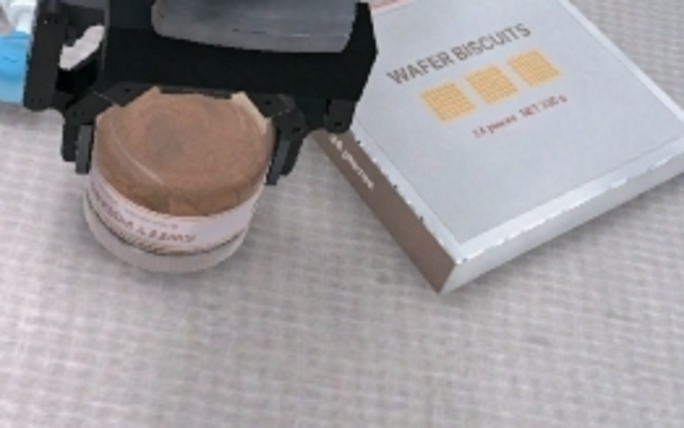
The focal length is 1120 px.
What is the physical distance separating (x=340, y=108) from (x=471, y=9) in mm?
202

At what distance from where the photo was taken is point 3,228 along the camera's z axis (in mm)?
532

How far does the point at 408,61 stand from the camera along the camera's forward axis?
0.628 meters

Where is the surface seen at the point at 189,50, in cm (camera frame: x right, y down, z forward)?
(-5.0, -5.4, 36.8)

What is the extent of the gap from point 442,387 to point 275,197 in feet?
0.430

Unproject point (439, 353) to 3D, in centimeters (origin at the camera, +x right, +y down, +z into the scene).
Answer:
(4.8, 6.8, 55.3)

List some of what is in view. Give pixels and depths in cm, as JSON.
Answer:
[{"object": "white flat box", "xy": [447, 126], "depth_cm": 60.5}]

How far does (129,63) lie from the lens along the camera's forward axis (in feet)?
1.214

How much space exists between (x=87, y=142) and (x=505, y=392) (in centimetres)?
23.2

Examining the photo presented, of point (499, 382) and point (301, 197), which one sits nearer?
point (499, 382)

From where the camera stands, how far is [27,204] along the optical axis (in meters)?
0.543

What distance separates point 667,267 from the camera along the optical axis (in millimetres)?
626

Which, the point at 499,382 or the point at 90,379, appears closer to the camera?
the point at 90,379

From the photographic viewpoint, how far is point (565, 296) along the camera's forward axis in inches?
23.43

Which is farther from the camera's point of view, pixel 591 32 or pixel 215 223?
pixel 591 32

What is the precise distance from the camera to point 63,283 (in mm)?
523

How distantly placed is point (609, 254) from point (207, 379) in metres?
0.241

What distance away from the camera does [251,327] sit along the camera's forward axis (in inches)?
21.05
